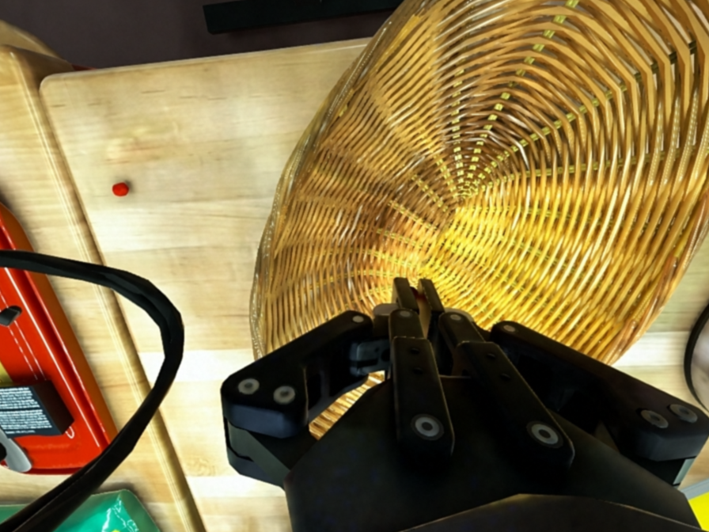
Question: depth from camera for the small black packet located at (22,398)
Answer: Around 21.8 centimetres

Question: How far back from the lens is the spot at pixel (264,417)?
Answer: Around 7.8 centimetres

Question: In three-dimensional space, how far apart are the small black packet located at (22,398) and the wicker basket located at (665,182)?
Answer: Around 38.3 centimetres

Question: Which one is closer to the lens, the wicker basket located at (665,182) or the spot at pixel (381,283), in this image?
Answer: The wicker basket located at (665,182)

Question: Who is nearer to the camera, the spot at pixel (331,429) or the spot at pixel (81,315)?
Answer: The spot at pixel (331,429)

